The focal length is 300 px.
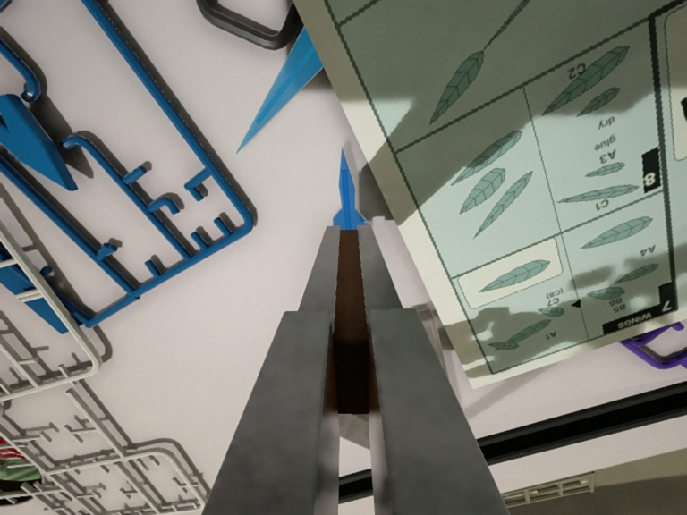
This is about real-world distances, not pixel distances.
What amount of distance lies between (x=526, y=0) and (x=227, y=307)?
0.431 ft

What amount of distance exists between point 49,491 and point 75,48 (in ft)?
0.756

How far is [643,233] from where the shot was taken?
97 mm

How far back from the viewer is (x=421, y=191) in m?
0.092

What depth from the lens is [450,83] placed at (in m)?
0.080

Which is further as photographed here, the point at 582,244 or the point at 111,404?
the point at 111,404

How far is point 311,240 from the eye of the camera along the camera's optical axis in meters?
0.106

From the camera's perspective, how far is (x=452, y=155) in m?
0.087

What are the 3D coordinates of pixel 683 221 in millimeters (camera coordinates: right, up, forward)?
(109, 12, 95)

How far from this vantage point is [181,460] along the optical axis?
163 mm

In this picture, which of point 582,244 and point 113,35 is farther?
point 582,244

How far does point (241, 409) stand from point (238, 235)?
0.093 meters

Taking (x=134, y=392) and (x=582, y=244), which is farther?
(x=134, y=392)

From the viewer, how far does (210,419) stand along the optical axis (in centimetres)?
14.8

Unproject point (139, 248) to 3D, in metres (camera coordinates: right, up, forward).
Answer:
(-0.074, 0.003, 0.108)

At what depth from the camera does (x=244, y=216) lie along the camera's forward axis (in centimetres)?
9.9

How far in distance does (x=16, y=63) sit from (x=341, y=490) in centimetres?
23.5
